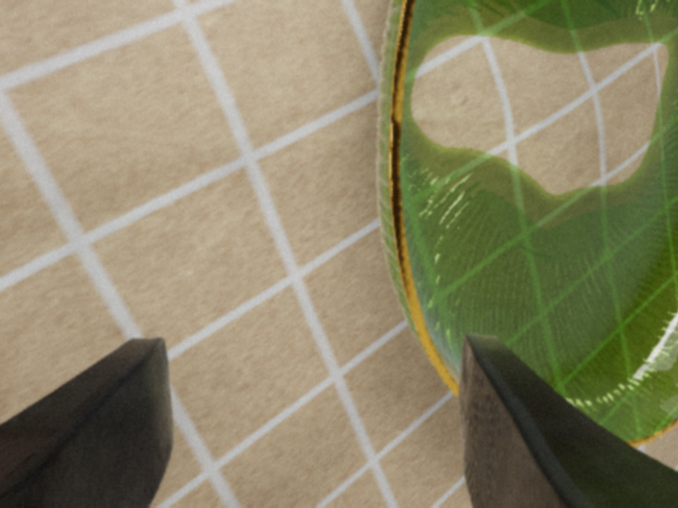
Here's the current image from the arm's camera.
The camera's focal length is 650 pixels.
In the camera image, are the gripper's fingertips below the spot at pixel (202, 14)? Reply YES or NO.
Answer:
YES.
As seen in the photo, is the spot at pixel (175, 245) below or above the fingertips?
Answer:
The spot at pixel (175, 245) appears above the fingertips in the photo.
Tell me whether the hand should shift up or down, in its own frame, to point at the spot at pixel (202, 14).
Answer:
In the gripper's own frame, pointing straight at the spot at pixel (202, 14) requires the gripper to move up.
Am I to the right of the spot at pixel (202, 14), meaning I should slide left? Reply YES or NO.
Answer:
YES
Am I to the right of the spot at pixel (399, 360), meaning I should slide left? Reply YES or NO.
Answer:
NO
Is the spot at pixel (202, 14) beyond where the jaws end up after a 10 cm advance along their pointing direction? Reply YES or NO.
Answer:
NO
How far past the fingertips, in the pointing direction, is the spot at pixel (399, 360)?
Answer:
Close to 8.6 cm.
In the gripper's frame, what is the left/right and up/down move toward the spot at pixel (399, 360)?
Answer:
The gripper should go 2.2 cm to the right and 4.9 cm down.
